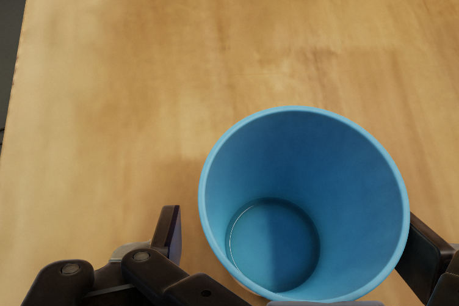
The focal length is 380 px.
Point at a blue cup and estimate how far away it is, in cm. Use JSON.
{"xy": [315, 196], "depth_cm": 20.0}
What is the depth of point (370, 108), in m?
0.256
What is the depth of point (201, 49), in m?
0.269
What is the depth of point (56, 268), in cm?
10.2
